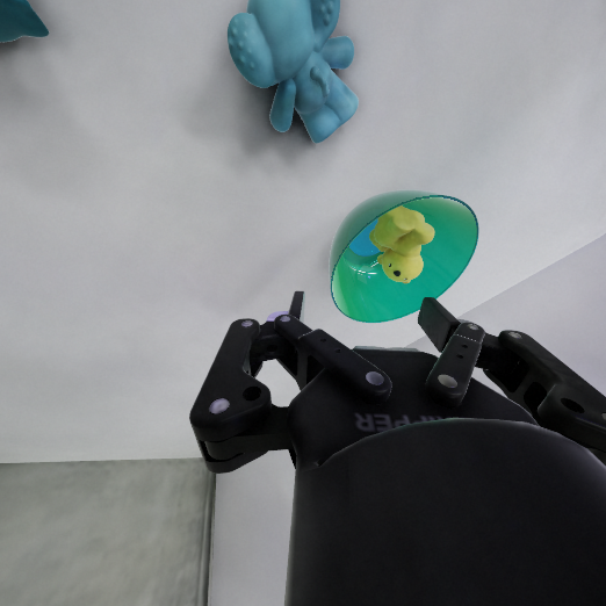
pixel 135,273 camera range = 26 cm
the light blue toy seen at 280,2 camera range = 12 cm
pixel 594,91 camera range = 20 cm
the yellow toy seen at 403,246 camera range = 23 cm
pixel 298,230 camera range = 26 cm
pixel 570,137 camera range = 23 cm
